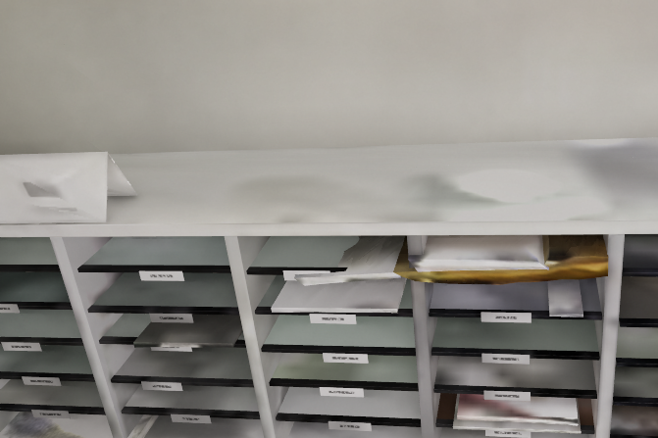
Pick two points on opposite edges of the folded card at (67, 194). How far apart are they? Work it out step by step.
Physical size: about 9.6 cm
Opposite edges: (67, 152), (68, 222)
Size in pixels = sqrt((68 - 67)^2 + (222 - 152)^2) = 70 px
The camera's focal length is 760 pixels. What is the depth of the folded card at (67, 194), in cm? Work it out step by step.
Distance = focal length * physical size / size in pixels = 760 * 9.6 / 70 = 104.2 cm
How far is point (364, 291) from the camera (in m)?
1.075
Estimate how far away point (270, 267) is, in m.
1.044
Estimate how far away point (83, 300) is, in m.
1.112
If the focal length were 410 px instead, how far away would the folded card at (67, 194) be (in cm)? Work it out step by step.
Distance = focal length * physical size / size in pixels = 410 * 9.6 / 70 = 56.2 cm
